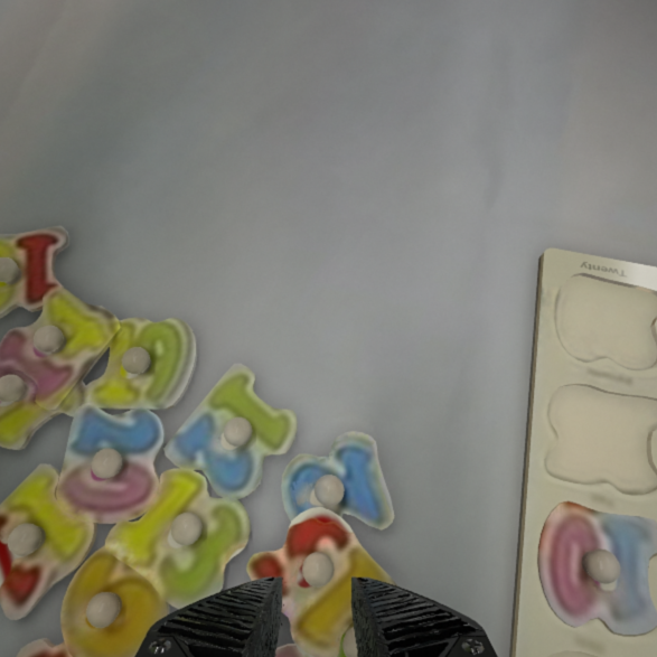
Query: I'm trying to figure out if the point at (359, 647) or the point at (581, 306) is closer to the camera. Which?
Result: point at (359, 647)
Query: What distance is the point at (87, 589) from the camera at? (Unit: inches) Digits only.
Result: 7.4
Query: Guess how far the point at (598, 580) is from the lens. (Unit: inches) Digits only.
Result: 7.2
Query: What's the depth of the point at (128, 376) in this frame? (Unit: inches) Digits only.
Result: 8.5
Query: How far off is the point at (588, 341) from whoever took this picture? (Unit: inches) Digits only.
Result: 8.8
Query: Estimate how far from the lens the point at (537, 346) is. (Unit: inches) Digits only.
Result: 8.7
